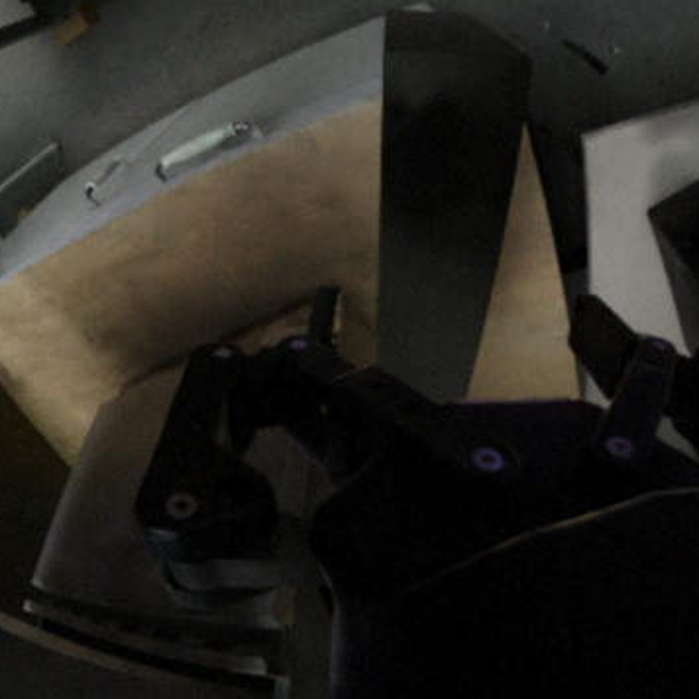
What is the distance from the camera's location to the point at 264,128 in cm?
46.8

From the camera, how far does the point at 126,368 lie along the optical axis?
588 millimetres

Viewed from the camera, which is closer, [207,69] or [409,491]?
[409,491]

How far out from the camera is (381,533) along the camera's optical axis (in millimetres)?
69

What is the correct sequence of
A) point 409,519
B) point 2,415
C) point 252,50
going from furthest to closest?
1. point 252,50
2. point 2,415
3. point 409,519

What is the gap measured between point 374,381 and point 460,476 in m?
0.029

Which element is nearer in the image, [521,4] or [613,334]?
[613,334]

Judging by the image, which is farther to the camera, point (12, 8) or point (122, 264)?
point (12, 8)

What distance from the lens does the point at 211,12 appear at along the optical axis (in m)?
0.940

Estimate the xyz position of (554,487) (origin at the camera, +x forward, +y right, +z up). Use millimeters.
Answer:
(75, 36, -26)

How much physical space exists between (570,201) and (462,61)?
1347 mm

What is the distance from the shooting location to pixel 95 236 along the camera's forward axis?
429 millimetres

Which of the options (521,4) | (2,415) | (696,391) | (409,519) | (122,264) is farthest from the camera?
(521,4)

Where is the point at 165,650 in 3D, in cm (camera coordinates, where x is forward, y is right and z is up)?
(25.9, -12.5, -21.1)

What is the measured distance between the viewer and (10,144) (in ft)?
4.051

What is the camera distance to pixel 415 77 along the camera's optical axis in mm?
160

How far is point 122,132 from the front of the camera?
1.208 m

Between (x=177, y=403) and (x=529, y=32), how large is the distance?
1.258 meters

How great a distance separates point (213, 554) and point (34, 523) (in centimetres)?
97.0

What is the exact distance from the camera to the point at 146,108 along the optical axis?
1.150 meters

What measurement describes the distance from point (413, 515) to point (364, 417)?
0.076 ft

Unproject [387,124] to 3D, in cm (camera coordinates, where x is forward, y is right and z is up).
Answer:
(17.6, 1.5, 9.3)

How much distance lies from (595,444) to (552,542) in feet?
0.139
